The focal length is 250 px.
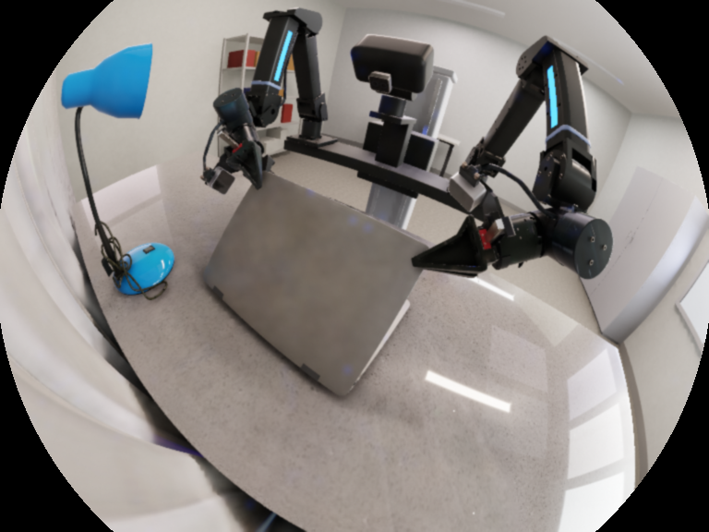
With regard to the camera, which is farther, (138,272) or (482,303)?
(482,303)

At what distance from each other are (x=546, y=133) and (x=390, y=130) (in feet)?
1.452

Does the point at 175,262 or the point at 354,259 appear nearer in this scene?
the point at 354,259

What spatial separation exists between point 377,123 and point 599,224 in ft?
2.263

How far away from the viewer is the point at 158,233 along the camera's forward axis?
44.3 centimetres

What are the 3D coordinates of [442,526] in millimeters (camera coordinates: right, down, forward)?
(104, 307, 160)

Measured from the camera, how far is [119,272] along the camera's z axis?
301 mm

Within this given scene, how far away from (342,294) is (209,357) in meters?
0.206

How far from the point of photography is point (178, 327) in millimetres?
301

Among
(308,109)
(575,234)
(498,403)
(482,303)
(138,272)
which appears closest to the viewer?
(575,234)

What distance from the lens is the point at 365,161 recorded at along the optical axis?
2.098 ft

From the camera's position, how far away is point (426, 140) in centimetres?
64.3

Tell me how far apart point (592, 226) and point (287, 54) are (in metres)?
0.596

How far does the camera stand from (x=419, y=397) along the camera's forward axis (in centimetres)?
30.1

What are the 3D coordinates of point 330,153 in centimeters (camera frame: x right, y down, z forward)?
(-7.1, -32.5, 66.4)

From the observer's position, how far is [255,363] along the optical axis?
0.296 m

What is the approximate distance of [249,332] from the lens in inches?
12.96
